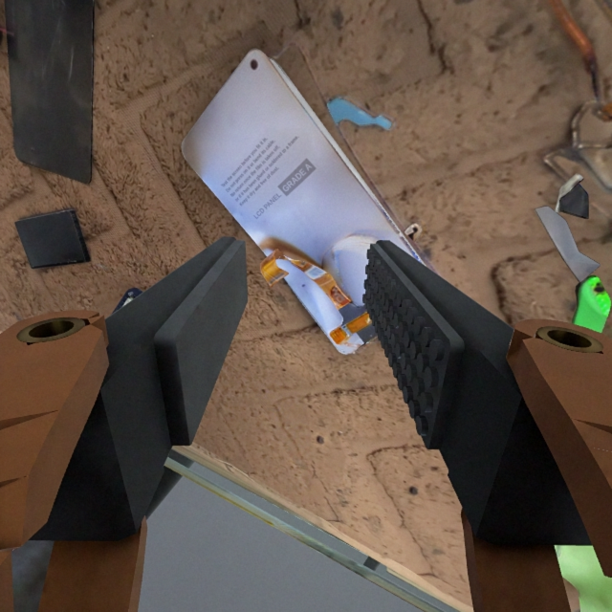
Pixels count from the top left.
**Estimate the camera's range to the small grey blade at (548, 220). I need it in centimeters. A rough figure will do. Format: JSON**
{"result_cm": 17}

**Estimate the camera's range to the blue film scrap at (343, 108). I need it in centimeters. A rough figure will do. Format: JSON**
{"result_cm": 19}

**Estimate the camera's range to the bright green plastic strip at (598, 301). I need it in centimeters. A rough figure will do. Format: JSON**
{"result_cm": 17}

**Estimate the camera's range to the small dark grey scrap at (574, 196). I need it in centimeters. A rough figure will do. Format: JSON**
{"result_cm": 17}

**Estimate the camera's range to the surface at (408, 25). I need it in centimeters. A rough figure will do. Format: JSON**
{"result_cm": 17}

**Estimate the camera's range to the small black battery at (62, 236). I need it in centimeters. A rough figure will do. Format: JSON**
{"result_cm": 27}

